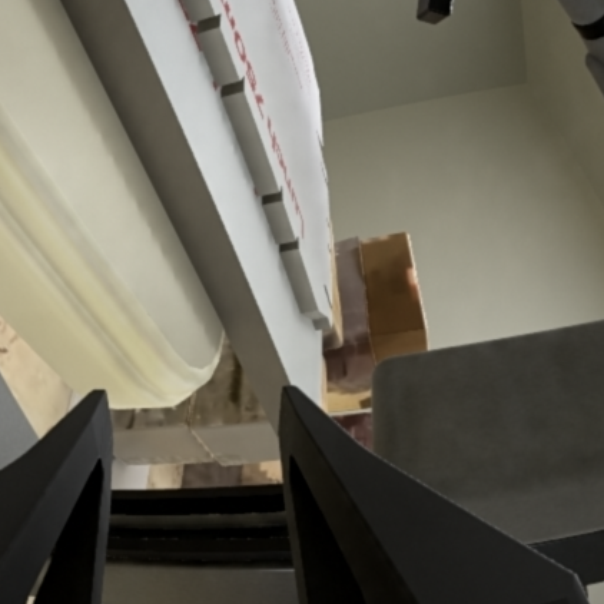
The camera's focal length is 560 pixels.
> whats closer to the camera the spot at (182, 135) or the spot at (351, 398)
spot at (182, 135)
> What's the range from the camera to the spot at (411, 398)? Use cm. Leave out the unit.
43.0
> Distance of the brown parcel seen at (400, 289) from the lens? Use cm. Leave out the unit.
177.0
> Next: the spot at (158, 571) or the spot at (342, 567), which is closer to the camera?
spot at (342, 567)
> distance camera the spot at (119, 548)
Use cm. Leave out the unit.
49.3
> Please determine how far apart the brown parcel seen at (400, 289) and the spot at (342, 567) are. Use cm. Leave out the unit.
170.2
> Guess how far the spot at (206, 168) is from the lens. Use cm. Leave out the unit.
18.4
